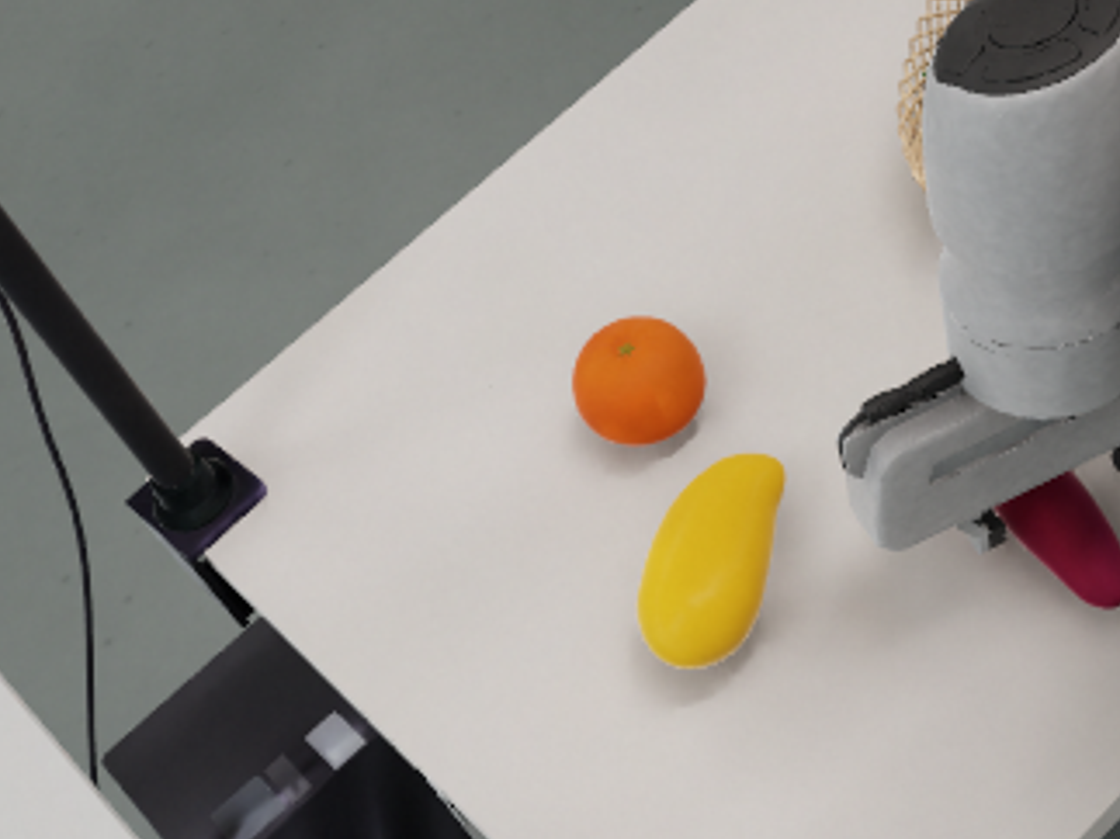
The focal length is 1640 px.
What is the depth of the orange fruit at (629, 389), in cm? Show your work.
Real size ≈ 7.6 cm
Opposite edges: (589, 429), (686, 333)
Apparent size = √((686 − 589)² + (429 − 333)²) = 136 px
Depth = focal length × real size / apparent size = 1640 × 7.6 / 136 = 91.6 cm
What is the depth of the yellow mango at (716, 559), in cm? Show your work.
Real size ≈ 6.1 cm
Opposite edges: (652, 547), (769, 570)
Apparent size = √((769 − 652)² + (570 − 547)²) = 119 px
Depth = focal length × real size / apparent size = 1640 × 6.1 / 119 = 84.1 cm
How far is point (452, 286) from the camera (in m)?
1.08
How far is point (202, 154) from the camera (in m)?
2.51
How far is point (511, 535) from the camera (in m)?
0.95
